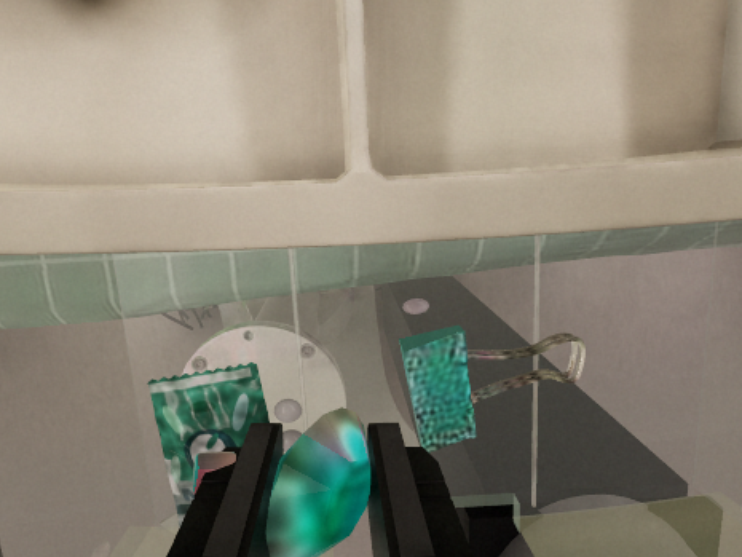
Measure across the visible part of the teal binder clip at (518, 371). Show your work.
True span ≈ 5.6 cm
Edges: (410, 396), (585, 356)
Span in the image = √((585 - 410)² + (396 - 356)²) = 180 px
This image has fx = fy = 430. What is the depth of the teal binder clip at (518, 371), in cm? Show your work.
Depth = focal length · true span / span in the image = 430 · 5.6 / 180 = 13.4 cm
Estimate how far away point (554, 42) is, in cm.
6.5
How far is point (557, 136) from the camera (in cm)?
6.7
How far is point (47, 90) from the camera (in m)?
0.066
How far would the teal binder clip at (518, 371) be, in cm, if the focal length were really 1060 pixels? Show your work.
Depth = focal length · true span / span in the image = 1060 · 5.6 / 180 = 33.0 cm
